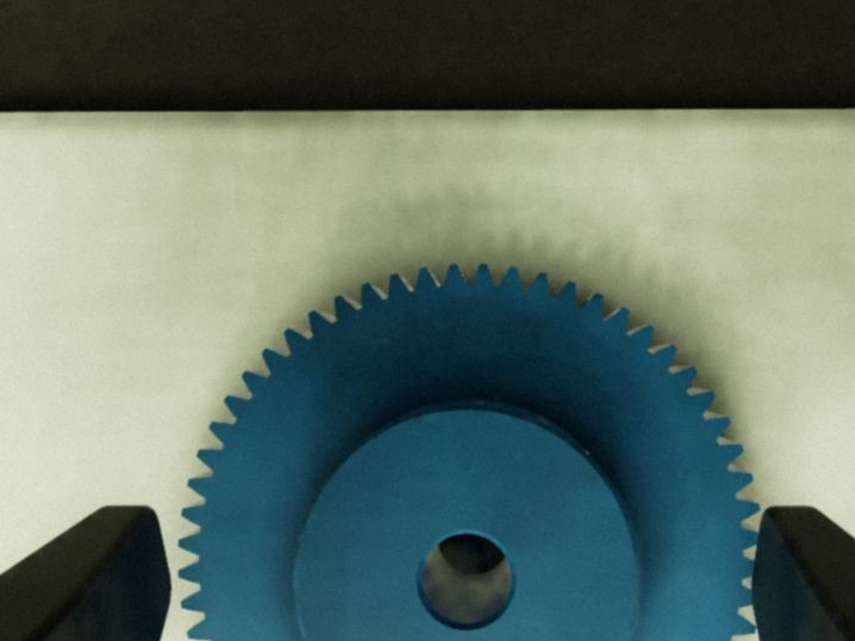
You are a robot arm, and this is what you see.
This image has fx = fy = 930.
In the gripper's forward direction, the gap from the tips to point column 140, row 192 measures 1.6 inches.
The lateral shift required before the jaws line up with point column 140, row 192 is 1.5 inches left.
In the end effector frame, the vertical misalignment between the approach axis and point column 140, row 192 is 0.7 inches up.
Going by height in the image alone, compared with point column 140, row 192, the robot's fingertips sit lower.
